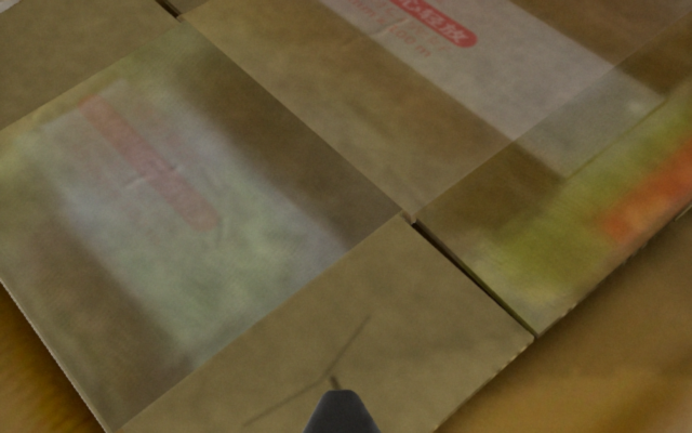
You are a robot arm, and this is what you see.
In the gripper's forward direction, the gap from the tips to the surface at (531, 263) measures 7.4 cm.
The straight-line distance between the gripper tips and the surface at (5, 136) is 15.5 cm.
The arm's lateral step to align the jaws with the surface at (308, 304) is 0.6 cm left.
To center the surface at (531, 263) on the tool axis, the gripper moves 4.7 cm right and 1.8 cm down.
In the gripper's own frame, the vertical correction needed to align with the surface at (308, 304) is 2.5 cm down.
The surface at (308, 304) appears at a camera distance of 18.6 cm.
